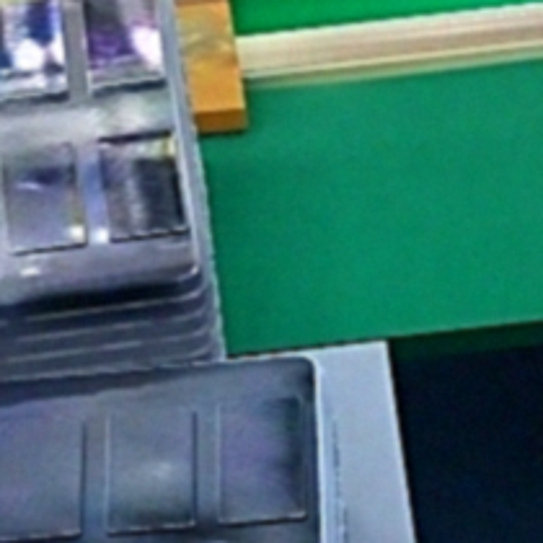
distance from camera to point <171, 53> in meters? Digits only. 2.56
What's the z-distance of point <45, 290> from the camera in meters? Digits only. 2.36
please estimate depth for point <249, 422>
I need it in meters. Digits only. 2.33
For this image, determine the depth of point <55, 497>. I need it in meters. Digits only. 2.30
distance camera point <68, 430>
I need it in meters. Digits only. 2.34
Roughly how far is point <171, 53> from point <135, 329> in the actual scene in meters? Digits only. 0.26
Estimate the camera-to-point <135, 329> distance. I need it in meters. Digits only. 2.38
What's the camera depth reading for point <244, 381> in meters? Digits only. 2.37
